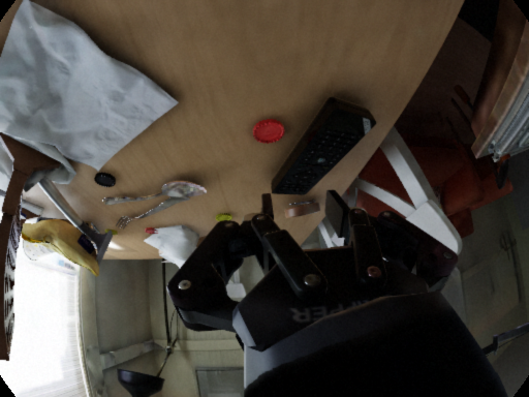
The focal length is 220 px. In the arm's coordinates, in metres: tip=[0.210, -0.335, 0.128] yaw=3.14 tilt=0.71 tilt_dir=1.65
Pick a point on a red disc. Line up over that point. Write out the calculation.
Red disc: pixel (265, 134)
Spot straight below the gripper: (281, 125)
Offset right in the picture ≈ -0.016 m
Offset up in the picture ≈ -0.013 m
Picture right, in the arm's axes = (cos(yaw), sin(yaw)) = (cos(3.14), sin(3.14)) = (-1.000, 0.002)
Picture up, in the arm's axes = (-sin(yaw), cos(yaw)) = (-0.002, -1.000)
Move = offset right × picture right + offset up × picture up = -0.016 × (-1.000, 0.002) + (-0.013) × (-0.002, -1.000) = (0.016, 0.013) m
Goal = tip + move = (0.210, -0.335) + (0.016, 0.013) = (0.226, -0.322) m
Length of the move = √(0.016² + 0.013²) = 0.021 m
Lined up to begin with (within 0.02 m)? 0.021 ≥ 0.02, so no
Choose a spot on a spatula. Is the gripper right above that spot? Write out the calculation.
Spatula: pixel (74, 218)
Spot straight below the gripper: (281, 125)
Offset right in the picture ≈ -0.347 m
Offset up in the picture ≈ -0.104 m
Picture right, in the arm's axes = (cos(yaw), sin(yaw)) = (cos(3.14), sin(3.14)) = (-1.000, 0.002)
Picture up, in the arm's axes = (-sin(yaw), cos(yaw)) = (-0.002, -1.000)
Move = offset right × picture right + offset up × picture up = -0.347 × (-1.000, 0.002) + (-0.104) × (-0.002, -1.000) = (0.347, 0.103) m
Goal = tip + move = (0.210, -0.335) + (0.347, 0.103) = (0.557, -0.232) m
Length of the move = √(0.347² + 0.103²) = 0.362 m
Lined up (within 0.02 m)? 0.362 ≥ 0.02, so no
